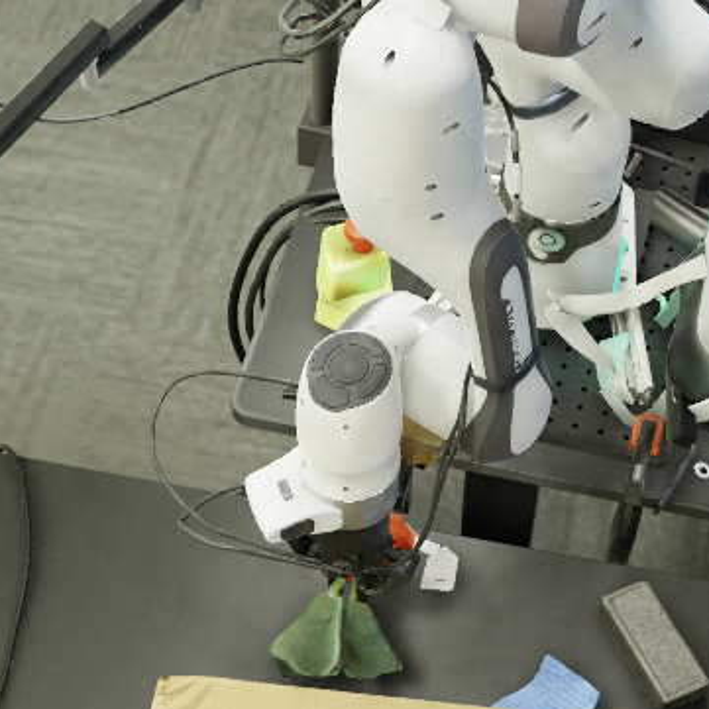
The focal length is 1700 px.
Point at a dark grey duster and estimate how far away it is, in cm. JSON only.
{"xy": [629, 629], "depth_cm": 162.3}
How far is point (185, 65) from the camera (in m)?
3.14
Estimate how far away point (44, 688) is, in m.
1.62
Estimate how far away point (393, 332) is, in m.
1.39
